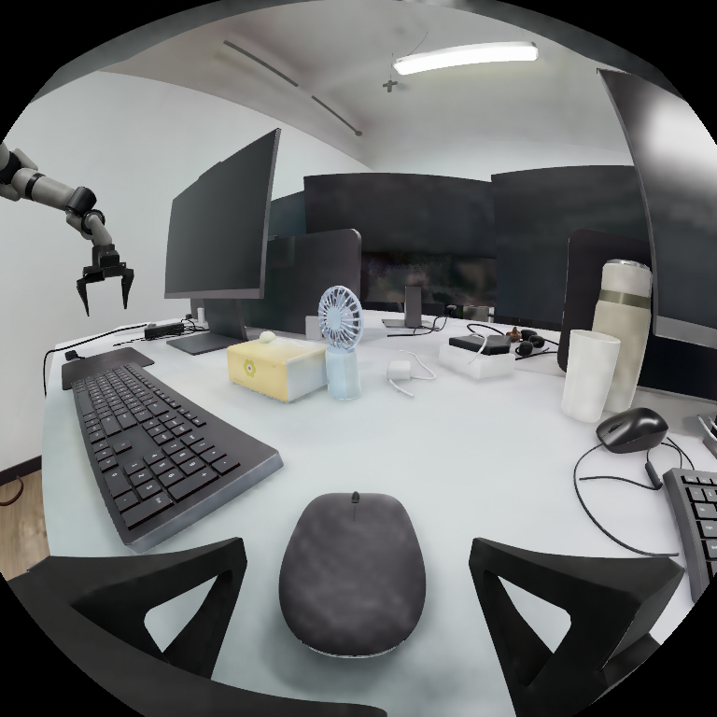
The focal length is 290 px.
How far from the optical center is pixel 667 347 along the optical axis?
0.280 meters

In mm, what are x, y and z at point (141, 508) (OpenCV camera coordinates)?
(-137, 95, 128)

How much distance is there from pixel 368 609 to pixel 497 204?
81.0 centimetres

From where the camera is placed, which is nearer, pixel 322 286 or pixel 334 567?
pixel 334 567

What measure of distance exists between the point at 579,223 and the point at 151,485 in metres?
0.818

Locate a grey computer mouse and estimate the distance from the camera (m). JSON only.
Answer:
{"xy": [368, 542], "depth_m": 0.108}

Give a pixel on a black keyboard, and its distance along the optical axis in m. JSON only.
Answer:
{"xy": [150, 455], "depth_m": 0.181}

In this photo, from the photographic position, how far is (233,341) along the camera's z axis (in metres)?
0.636

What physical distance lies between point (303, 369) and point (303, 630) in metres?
0.290

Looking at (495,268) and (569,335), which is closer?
(569,335)

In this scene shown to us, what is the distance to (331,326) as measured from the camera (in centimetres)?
32.8

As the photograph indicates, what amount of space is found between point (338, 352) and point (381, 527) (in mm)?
233

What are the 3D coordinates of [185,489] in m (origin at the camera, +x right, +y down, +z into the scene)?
(-0.115, 0.087, 0.153)

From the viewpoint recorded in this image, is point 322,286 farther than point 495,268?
No

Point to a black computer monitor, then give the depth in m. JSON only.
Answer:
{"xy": [201, 235], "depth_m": 0.570}

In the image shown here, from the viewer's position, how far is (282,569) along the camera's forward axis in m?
0.099

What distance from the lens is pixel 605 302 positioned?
27.5 cm

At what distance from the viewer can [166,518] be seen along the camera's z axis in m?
0.128

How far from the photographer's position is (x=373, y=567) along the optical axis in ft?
0.311

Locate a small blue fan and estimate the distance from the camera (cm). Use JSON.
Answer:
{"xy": [335, 361], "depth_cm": 33.1}

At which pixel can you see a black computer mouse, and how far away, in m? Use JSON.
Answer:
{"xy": [628, 428], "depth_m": 0.192}

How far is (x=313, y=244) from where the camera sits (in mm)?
618

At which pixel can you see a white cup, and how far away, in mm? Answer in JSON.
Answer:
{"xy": [587, 378], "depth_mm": 246}
